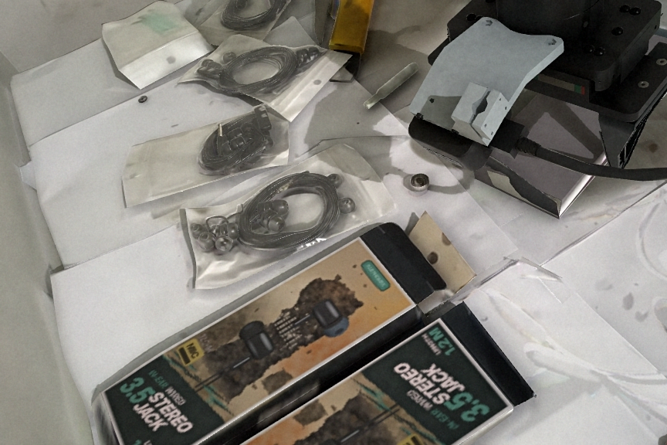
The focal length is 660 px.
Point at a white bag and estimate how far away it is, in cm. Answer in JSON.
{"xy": [144, 62], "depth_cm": 60.5}
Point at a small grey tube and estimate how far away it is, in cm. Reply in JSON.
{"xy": [399, 79], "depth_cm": 54.0}
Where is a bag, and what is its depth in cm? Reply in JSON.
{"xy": [245, 64], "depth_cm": 58.8}
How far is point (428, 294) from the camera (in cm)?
39.3
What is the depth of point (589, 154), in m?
0.44
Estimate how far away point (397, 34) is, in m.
0.59
